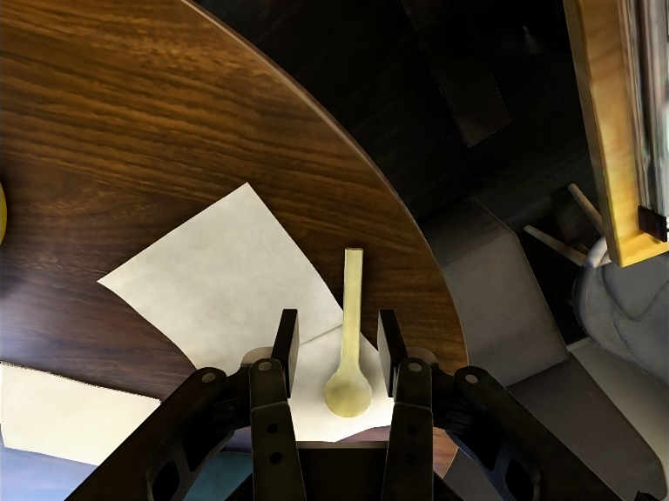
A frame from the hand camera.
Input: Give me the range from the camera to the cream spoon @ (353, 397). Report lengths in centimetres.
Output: 26.5
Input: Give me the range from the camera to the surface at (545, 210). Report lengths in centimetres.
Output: 133.5
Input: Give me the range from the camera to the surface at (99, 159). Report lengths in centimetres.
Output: 17.7
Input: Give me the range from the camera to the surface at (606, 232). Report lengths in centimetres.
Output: 46.7
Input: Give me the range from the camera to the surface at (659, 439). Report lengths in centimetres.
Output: 126.6
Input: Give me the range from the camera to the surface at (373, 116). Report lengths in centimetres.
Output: 114.2
